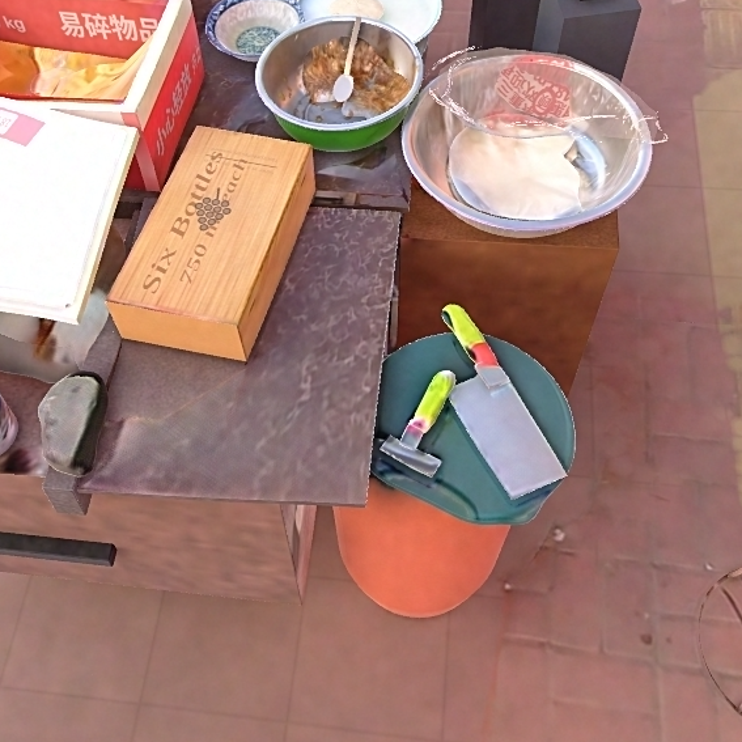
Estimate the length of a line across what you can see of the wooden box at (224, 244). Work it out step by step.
True size ≈ 21.2 cm
Edge pixels: (150, 214), (285, 269)
Size in pixels = √((285 − 150)² + (269 − 214)²) = 146 px
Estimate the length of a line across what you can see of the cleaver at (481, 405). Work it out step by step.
True size ≈ 9.1 cm
Edge pixels: (460, 418), (514, 386)
Size in pixels = √((514 − 460)² + (418 − 386)²) = 63 px
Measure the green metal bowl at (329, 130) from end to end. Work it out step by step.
True size ≈ 25.9 cm
Edge pixels: (280, 124), (404, 34)
Size in pixels = √((404 − 280)² + (124 − 34)²) = 153 px
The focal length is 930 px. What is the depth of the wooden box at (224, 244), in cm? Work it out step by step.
Distance from the camera = focal length × true size / size in pixels = 930 × 21.2 / 146 = 135.0 cm
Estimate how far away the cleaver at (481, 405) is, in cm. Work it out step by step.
Distance from the camera = focal length × true size / size in pixels = 930 × 9.1 / 63 = 134.3 cm
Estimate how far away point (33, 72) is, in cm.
163.9
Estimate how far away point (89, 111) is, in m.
1.386
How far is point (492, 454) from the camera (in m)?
1.258
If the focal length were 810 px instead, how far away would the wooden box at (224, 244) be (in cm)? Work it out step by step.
Distance from the camera = focal length × true size / size in pixels = 810 × 21.2 / 146 = 117.6 cm
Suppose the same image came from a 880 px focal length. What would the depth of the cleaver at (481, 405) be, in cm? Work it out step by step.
Distance from the camera = focal length × true size / size in pixels = 880 × 9.1 / 63 = 127.1 cm
